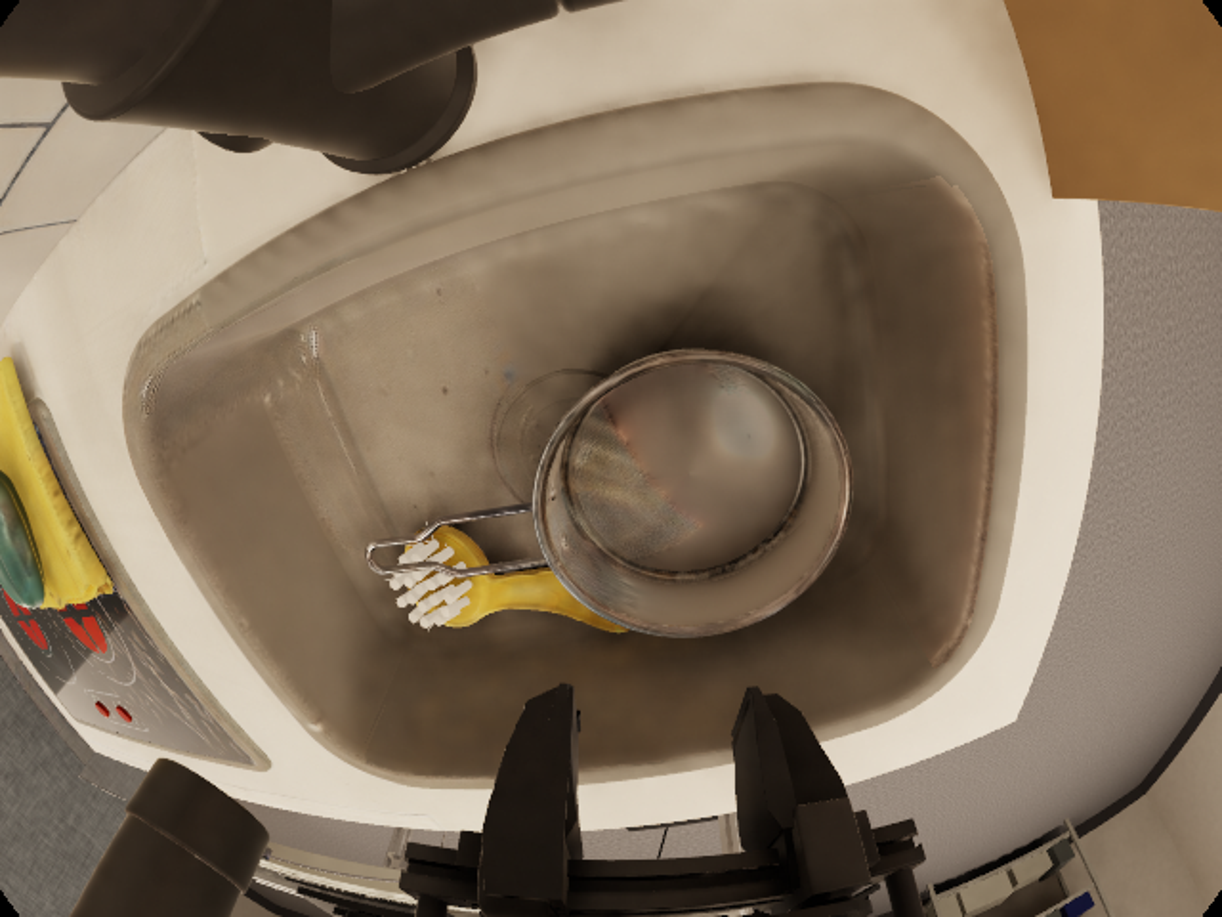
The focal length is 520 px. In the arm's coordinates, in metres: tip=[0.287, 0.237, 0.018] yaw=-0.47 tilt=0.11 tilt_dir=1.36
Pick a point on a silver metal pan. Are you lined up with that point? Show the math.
Silver metal pan: pixel (680, 457)
Where the gripper would land: (647, 523)
Offset right in the picture ≈ 0.011 m
Offset up in the picture ≈ 0.026 m
Picture right, in the arm's axes = (cos(yaw), sin(yaw)) = (cos(-0.47), sin(-0.47)) = (0.892, -0.453)
Picture up, in the arm's axes = (-sin(yaw), cos(yaw)) = (0.453, 0.892)
Move = offset right × picture right + offset up × picture up = 0.011 × (0.892, -0.453) + 0.026 × (0.453, 0.892) = (0.022, 0.018) m
Target = tip + move = (0.287, 0.237) + (0.022, 0.018) = (0.309, 0.255) m
Length of the move = √(0.022² + 0.018²) = 0.028 m
Lined up (within 0.02 m)? 0.028 ≥ 0.02, so no
